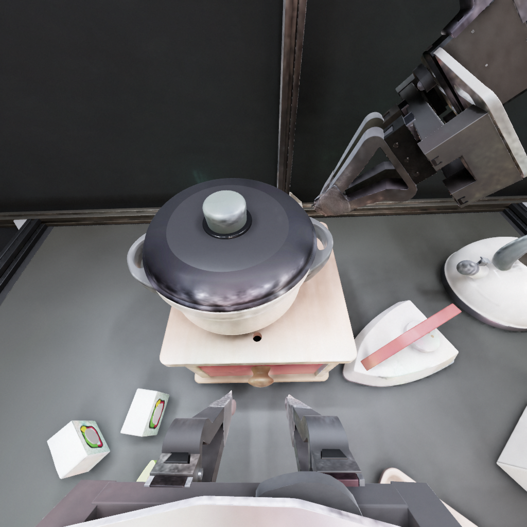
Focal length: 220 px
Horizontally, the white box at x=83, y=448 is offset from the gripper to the left.
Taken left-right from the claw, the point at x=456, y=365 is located 23 cm to the right.
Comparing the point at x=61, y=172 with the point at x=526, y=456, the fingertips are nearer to the point at x=526, y=456.
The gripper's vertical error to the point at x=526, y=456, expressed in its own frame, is 5 cm down.
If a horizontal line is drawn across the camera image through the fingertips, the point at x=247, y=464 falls below it.
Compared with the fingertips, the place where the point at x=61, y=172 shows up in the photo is higher.
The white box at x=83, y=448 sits 20 cm from the camera.
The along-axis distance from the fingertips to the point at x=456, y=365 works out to 8 cm.
